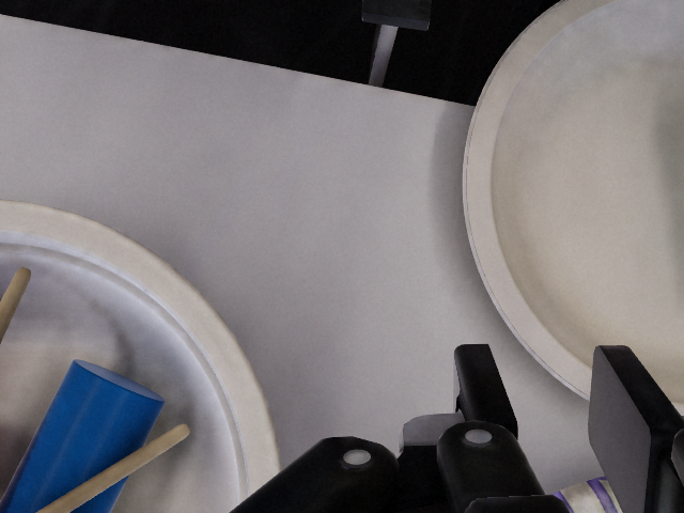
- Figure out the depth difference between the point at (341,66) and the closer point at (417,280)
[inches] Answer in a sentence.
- The gap is 31.2 inches.
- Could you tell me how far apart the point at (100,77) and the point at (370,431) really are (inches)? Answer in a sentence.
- The distance is about 5.8 inches.
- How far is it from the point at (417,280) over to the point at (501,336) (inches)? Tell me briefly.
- 1.3 inches or so.
